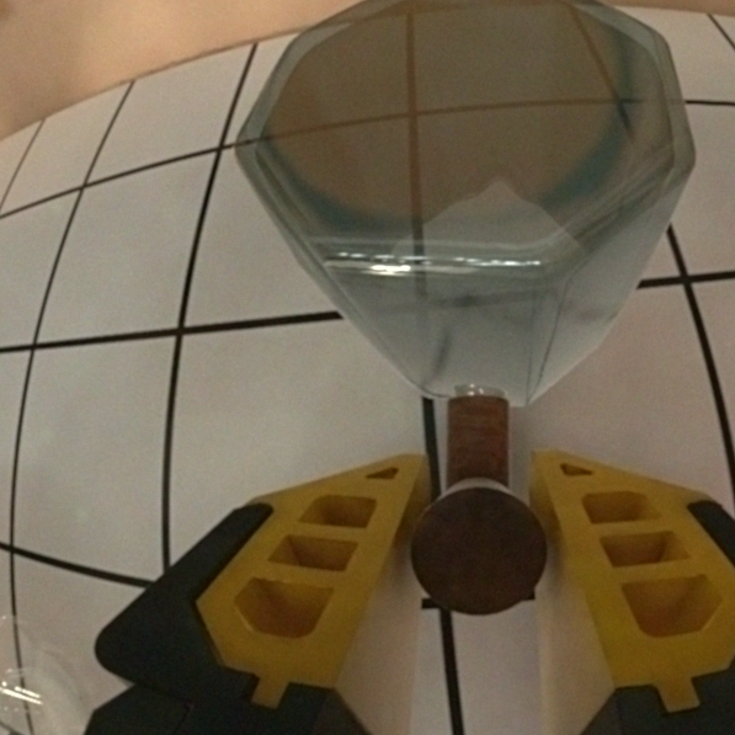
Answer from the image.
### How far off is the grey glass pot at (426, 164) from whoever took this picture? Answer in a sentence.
From the lens, the grey glass pot at (426, 164) is about 2.7 inches away.

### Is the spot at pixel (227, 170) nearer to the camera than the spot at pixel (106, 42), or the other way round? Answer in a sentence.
From the camera's viewpoint, the closer of the spot at pixel (106, 42) and the spot at pixel (227, 170) is the spot at pixel (227, 170).

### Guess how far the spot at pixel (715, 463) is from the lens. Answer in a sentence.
The spot at pixel (715, 463) lies at roughly 4.9 inches from the camera.

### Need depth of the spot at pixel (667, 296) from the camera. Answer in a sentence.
Looking through the camera, the spot at pixel (667, 296) is about 5.8 inches away.

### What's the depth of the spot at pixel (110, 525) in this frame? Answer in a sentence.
By my estimate, the spot at pixel (110, 525) is 6.7 inches from the camera.

